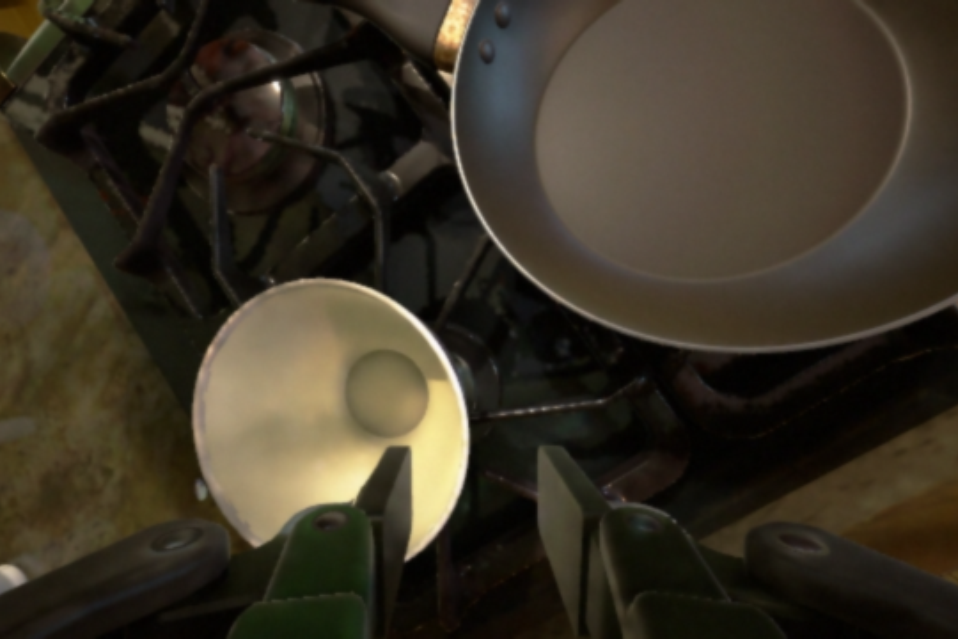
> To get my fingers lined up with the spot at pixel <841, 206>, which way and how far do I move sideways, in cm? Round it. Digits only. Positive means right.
+14
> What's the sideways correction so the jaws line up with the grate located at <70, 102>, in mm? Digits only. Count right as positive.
-285
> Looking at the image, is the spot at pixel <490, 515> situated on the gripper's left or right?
right
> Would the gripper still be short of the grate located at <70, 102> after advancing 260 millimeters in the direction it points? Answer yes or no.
No.
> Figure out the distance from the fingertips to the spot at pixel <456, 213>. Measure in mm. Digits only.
191
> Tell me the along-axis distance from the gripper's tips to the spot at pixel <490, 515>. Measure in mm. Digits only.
157
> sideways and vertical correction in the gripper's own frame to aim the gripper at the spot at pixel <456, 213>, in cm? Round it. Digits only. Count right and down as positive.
[-1, -11]
